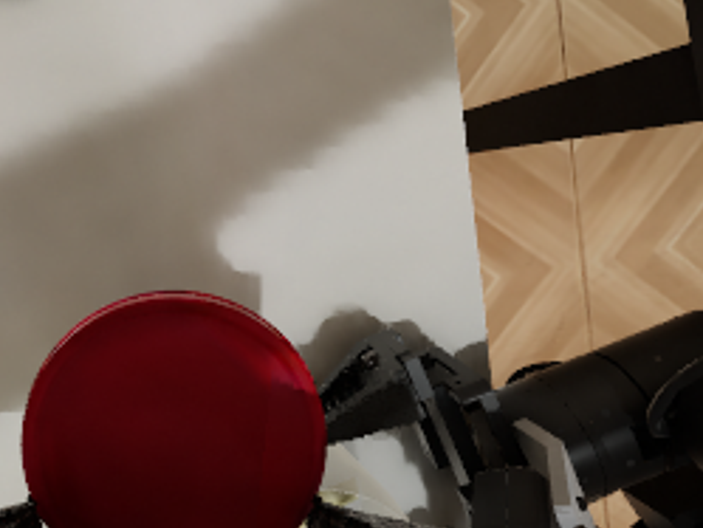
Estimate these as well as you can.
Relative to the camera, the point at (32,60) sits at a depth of 278 millimetres.
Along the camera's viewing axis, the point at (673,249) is 1240 millimetres out.
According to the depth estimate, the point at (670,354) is 306 millimetres from the camera.
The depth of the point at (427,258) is 341 millimetres.
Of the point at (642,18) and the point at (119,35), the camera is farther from the point at (642,18).
